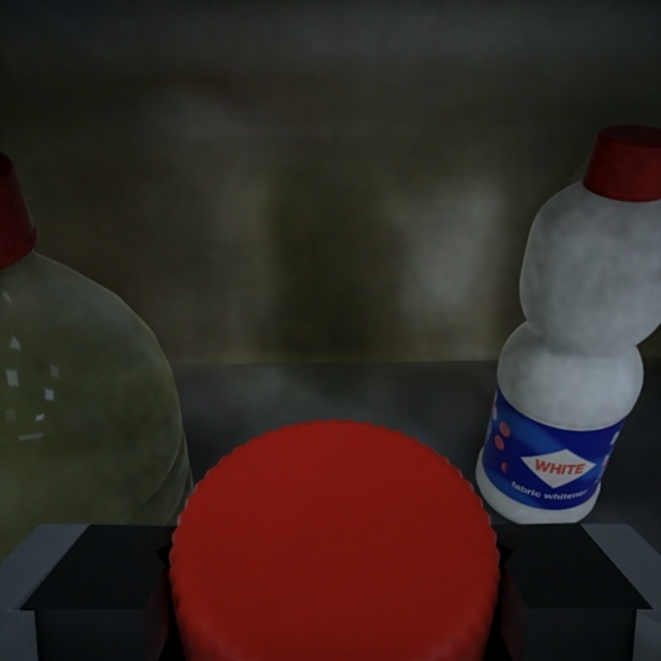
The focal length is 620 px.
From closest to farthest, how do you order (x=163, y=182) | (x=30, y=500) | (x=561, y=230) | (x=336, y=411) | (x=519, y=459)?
(x=30, y=500) < (x=561, y=230) < (x=519, y=459) < (x=163, y=182) < (x=336, y=411)

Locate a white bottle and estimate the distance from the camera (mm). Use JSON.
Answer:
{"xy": [596, 373], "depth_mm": 284}

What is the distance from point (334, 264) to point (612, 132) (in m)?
0.226

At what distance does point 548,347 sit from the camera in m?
0.290

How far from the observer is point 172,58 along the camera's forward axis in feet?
1.183

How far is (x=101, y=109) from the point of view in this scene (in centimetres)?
37.7

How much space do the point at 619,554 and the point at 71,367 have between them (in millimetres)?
118

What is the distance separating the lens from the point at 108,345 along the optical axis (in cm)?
14.8

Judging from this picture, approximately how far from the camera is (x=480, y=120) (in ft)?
1.263

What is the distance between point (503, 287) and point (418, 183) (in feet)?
0.344

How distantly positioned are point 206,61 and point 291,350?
0.215 meters

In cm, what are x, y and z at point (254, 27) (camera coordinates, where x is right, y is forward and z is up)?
(-4.3, 35.2, 17.2)

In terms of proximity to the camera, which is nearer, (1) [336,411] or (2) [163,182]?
(2) [163,182]

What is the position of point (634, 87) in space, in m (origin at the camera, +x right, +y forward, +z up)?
(0.183, 0.375, 0.147)

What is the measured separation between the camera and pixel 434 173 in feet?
1.325

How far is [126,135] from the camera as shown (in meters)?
0.386

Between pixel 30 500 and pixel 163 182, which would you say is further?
pixel 163 182

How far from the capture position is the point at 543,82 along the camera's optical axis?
1.222 ft
